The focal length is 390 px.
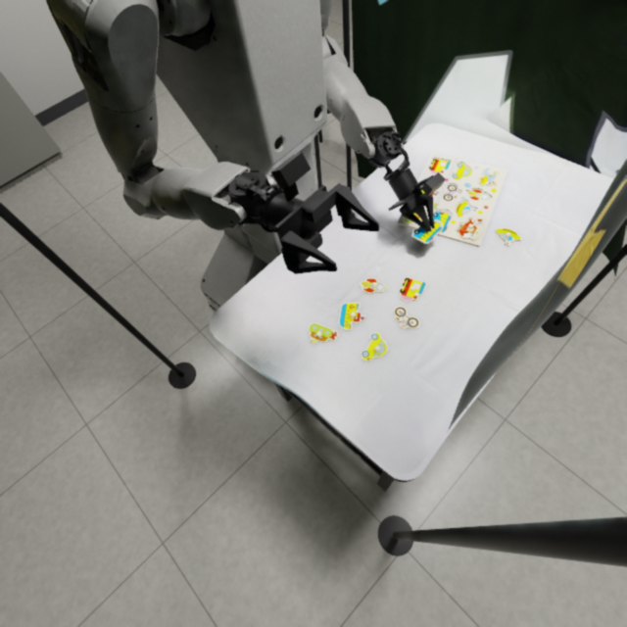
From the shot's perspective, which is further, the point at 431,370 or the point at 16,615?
the point at 16,615

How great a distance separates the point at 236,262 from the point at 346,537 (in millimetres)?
1044

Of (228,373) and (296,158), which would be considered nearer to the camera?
(296,158)

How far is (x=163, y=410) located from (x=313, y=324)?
1025 mm

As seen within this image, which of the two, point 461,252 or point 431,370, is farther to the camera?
point 461,252

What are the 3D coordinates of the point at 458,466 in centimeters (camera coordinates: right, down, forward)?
(52.8, 56.1, 142.2)

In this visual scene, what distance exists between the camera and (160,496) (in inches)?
57.88

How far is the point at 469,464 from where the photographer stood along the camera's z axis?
1.42 m

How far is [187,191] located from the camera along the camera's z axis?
2.236 feet

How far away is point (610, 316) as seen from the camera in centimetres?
165.1

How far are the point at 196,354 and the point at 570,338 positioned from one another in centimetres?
160.7

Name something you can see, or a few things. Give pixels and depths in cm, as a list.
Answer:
- wooden vehicle puzzle board (452, 204): 106.5 cm

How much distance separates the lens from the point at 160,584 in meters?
1.33

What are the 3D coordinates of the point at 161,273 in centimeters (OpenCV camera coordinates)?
(-78.3, -20.4, 200.0)

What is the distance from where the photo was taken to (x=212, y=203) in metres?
0.65

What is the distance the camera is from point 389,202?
3.603ft

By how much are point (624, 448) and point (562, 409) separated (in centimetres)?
22.3

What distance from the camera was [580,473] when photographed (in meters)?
1.37
